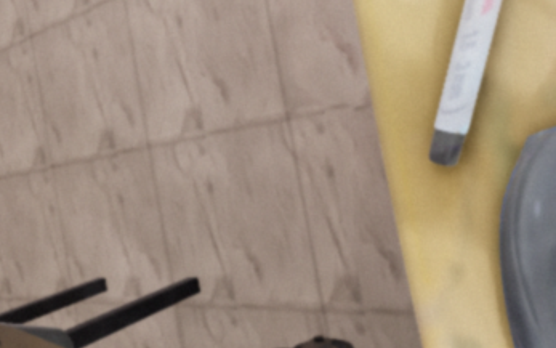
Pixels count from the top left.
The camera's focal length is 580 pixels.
Measured from the camera, pixel (481, 64) is 340mm away.
Looking through the camera, pixel (519, 242) is about 338mm away.
Seen from the camera, pixel (473, 108) lies at a depth of 349mm.
